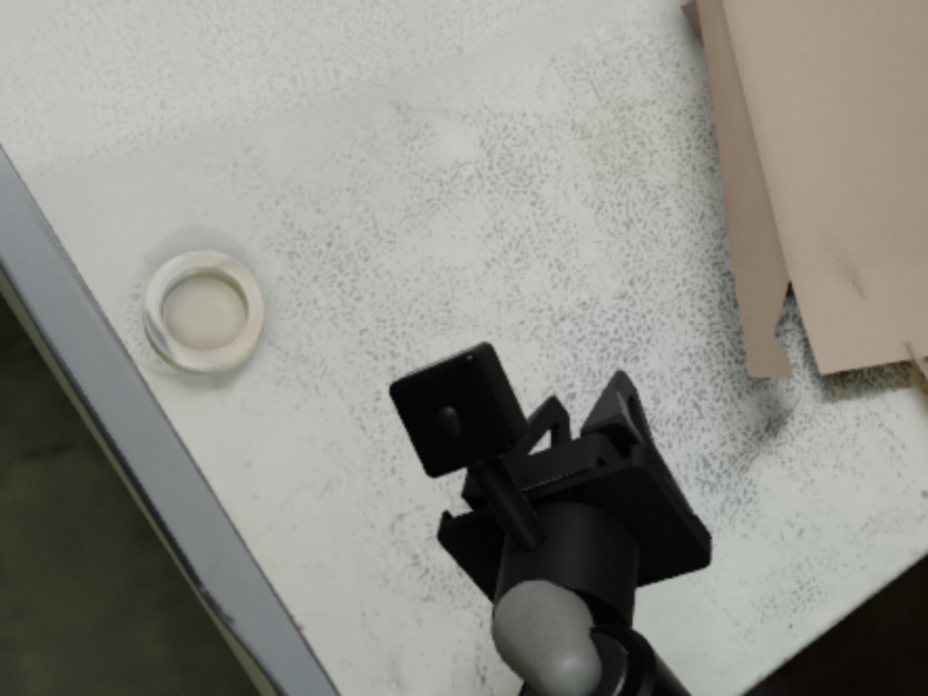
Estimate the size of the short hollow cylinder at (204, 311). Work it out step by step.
Real size ~ 6.4 cm
Opposite edges: (204, 251), (204, 375)
Apparent size = 375 - 251 = 124 px
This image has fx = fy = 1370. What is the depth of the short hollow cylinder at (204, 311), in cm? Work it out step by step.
Depth = focal length * real size / apparent size = 1370 * 6.4 / 124 = 70.7 cm
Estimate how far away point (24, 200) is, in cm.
71.5
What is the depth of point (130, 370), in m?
0.709
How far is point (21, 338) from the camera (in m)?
1.539
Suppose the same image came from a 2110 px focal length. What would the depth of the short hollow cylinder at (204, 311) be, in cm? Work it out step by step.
Depth = focal length * real size / apparent size = 2110 * 6.4 / 124 = 108.9 cm
